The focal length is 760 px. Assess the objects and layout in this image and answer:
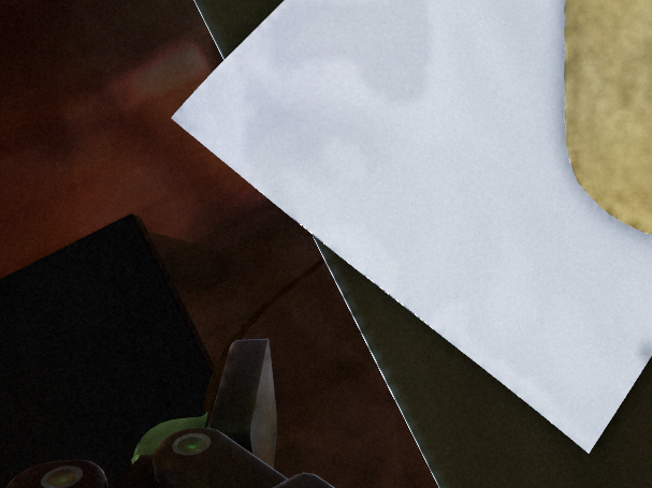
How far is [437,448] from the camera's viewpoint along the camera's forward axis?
0.899ft

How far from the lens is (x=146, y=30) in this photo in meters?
1.03

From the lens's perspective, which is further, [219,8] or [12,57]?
[12,57]

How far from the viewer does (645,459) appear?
27.4 cm

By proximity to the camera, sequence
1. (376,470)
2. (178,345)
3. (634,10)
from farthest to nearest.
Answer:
(376,470) > (178,345) > (634,10)

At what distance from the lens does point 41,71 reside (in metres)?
1.03

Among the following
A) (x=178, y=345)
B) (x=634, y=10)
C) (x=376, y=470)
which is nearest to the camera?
(x=634, y=10)

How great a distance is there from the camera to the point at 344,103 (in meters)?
0.27

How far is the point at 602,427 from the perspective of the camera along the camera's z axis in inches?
10.65

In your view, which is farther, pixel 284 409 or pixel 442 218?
pixel 284 409

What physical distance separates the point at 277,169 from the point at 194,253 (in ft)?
1.78

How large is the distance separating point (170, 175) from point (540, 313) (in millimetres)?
811

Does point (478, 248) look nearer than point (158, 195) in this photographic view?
Yes

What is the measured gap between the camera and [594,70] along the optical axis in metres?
0.27

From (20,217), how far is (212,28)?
0.82 m

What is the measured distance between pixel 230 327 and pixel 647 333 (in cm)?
78.3

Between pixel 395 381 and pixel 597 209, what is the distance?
0.10m

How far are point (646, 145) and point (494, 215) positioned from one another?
0.194 feet

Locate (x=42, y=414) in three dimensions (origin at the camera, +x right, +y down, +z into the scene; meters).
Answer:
(-0.207, 0.125, 0.560)

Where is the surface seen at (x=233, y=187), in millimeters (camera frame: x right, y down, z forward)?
(-124, -77, 1021)

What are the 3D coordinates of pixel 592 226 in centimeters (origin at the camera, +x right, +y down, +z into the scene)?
(9.7, -0.6, 27.5)

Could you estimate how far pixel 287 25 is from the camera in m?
0.27

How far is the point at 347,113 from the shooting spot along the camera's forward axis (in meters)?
0.27
